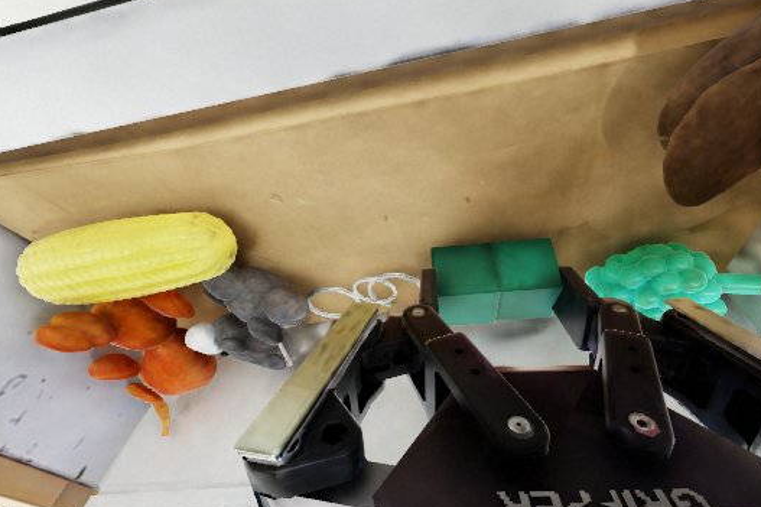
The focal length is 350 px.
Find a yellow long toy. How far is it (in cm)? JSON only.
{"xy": [57, 262], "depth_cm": 13.3}
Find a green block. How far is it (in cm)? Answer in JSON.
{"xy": [522, 265], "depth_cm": 16.1}
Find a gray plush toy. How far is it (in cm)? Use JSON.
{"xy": [249, 286], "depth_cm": 16.2}
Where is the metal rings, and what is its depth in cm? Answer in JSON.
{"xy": [399, 275], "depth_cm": 18.5}
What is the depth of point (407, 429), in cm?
16.3
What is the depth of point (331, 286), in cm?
19.3
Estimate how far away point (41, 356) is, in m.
0.157
